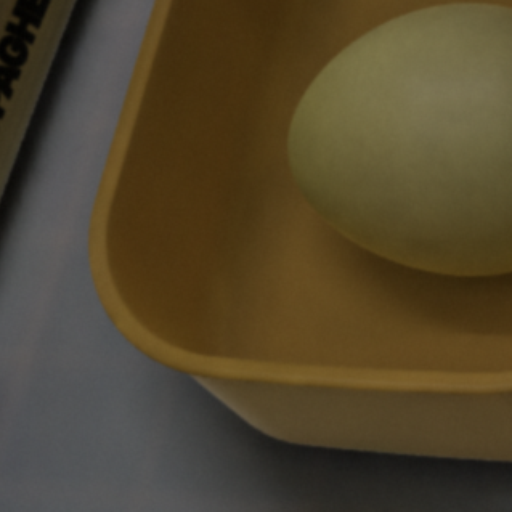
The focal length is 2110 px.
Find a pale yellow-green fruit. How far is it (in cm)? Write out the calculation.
Pixel: (418, 169)
Edge pixels: (451, 4), (451, 274)
Size in pixels = 274 - 4 = 270 px
Physical size: about 6.9 cm
Depth = focal length * physical size / size in pixels = 2110 * 6.9 / 270 = 53.9 cm
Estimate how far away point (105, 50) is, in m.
0.67
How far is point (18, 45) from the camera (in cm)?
64.9
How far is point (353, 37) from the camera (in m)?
0.64
